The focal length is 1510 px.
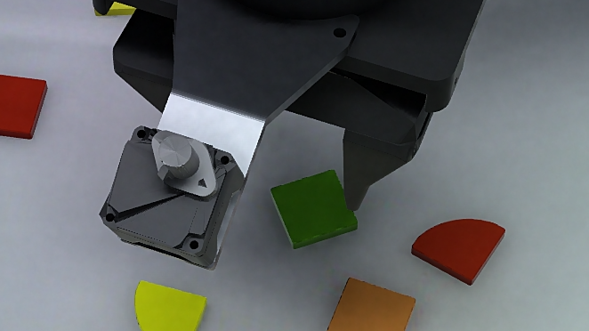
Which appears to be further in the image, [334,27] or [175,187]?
[334,27]

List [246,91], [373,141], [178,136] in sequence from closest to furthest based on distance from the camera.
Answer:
[178,136]
[246,91]
[373,141]

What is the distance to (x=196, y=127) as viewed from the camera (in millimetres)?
372

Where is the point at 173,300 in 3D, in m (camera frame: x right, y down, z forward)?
(-0.042, 0.047, 0.528)

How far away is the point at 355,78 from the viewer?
401mm

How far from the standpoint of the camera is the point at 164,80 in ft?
1.380

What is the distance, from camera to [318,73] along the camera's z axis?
1.250ft

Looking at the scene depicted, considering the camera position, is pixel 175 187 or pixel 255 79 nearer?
pixel 175 187

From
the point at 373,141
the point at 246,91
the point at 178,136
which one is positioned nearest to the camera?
the point at 178,136

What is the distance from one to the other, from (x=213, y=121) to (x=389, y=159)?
0.064 metres

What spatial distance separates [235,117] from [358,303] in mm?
170

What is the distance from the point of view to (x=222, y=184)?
0.347 m

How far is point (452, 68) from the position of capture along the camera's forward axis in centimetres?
38.7

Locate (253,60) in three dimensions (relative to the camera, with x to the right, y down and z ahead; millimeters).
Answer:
(-10, -27, 382)

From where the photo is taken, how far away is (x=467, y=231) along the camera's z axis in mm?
542

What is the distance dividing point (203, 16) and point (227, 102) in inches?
1.17

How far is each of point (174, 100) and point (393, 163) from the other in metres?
0.073

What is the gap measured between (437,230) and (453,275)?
17 mm

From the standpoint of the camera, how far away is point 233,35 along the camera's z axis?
387mm

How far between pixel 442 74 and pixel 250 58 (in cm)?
4.9

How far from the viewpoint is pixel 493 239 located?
540 mm

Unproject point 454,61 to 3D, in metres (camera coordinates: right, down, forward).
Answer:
(0.041, -0.027, 0.388)

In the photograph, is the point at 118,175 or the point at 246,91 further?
the point at 246,91
